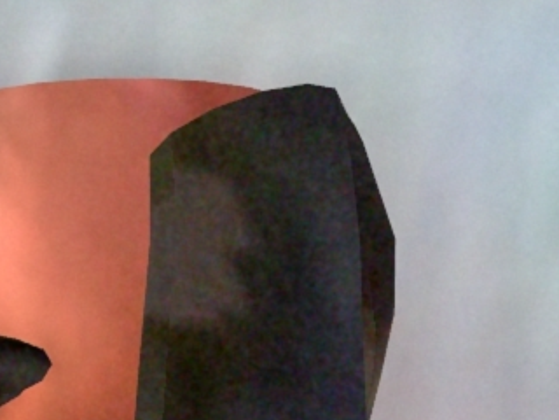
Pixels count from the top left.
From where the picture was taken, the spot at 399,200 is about twenty-one centimetres away.
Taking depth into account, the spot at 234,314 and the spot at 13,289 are nine centimetres apart.
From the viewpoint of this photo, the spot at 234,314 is nine centimetres away.
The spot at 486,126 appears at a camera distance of twenty-two centimetres.
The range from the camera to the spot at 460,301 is twenty centimetres.
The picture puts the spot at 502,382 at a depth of nineteen centimetres.
